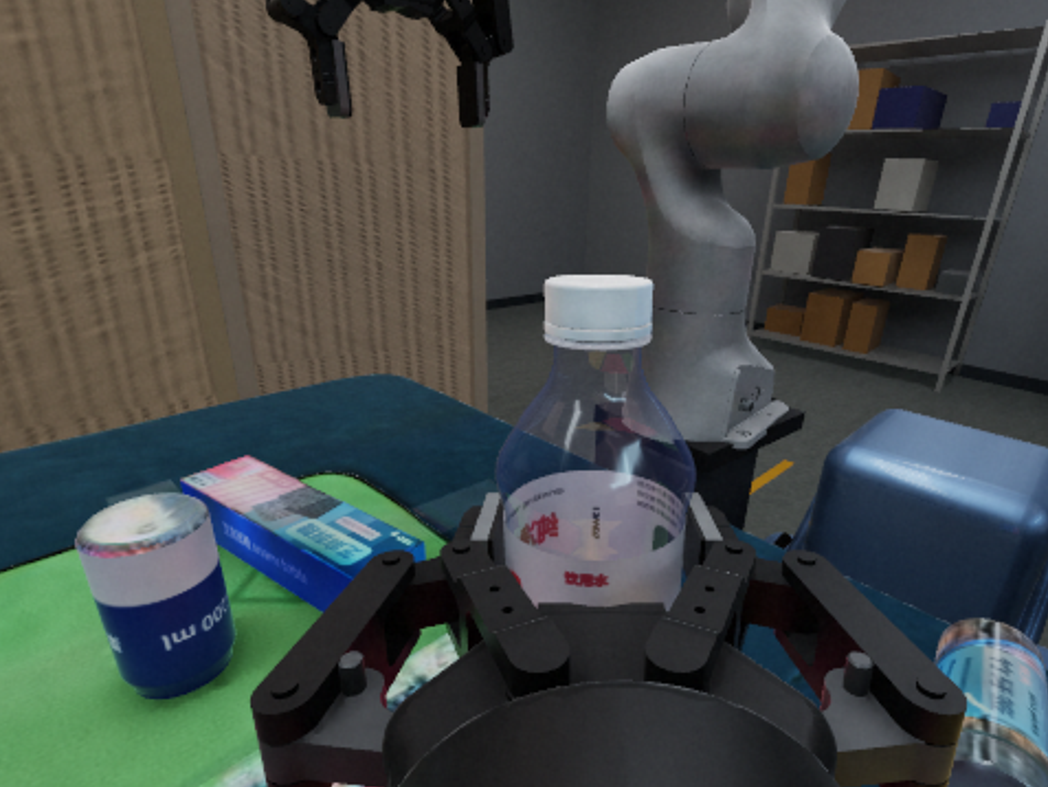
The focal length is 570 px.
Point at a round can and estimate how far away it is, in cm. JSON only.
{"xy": [141, 555], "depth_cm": 27.5}
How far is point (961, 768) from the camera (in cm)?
25.1
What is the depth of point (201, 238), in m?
0.95
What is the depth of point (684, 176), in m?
0.57
